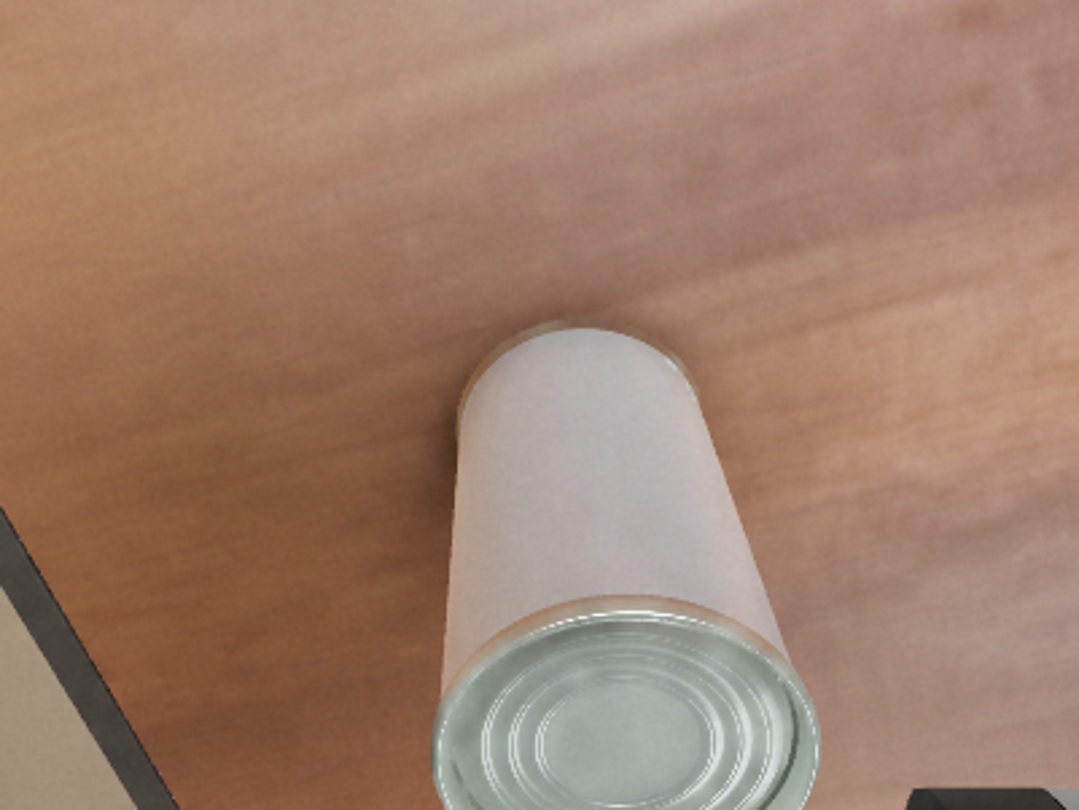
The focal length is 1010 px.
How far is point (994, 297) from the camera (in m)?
0.207
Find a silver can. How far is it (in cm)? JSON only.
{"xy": [561, 682], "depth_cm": 13.8}
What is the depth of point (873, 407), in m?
0.218
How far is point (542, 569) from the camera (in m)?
0.142
